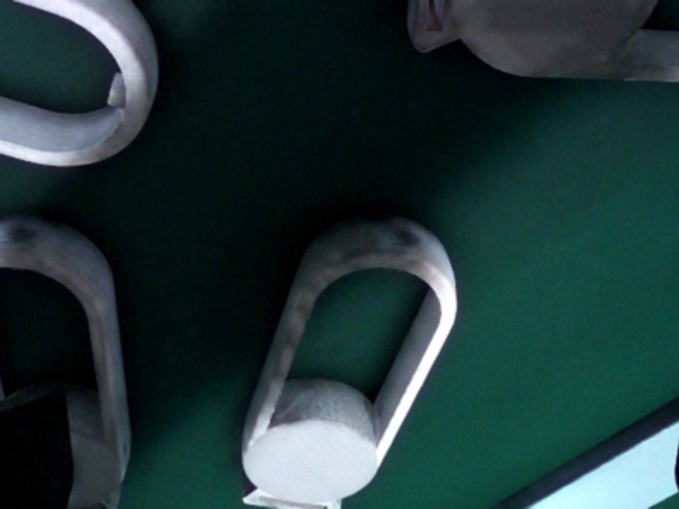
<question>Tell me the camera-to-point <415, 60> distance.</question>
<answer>25.2 centimetres</answer>
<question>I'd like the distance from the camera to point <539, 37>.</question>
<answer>22.4 centimetres</answer>
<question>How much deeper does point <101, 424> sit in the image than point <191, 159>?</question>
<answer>5.9 centimetres</answer>
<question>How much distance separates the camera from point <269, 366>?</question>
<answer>31.3 centimetres</answer>
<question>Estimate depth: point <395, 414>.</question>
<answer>32.1 centimetres</answer>
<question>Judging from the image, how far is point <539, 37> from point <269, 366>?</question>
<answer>15.0 centimetres</answer>
